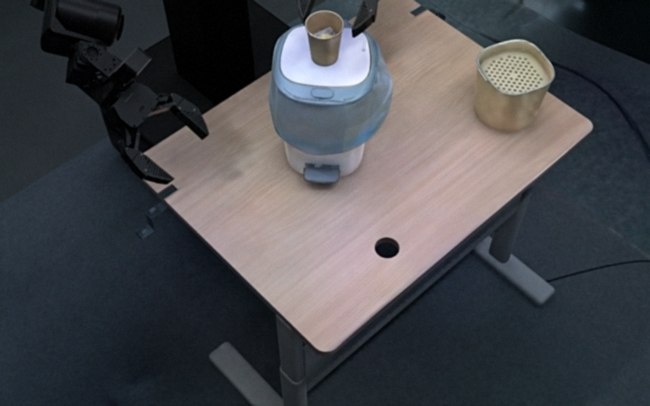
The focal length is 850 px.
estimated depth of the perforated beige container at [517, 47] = 5.9 feet.
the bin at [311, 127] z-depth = 5.2 feet.
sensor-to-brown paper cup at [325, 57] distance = 5.0 feet.
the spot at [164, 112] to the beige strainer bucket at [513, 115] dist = 3.3 feet.
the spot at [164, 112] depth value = 7.6 feet.
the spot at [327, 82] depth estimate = 5.0 feet.
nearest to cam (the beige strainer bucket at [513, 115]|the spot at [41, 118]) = The beige strainer bucket at [513, 115].
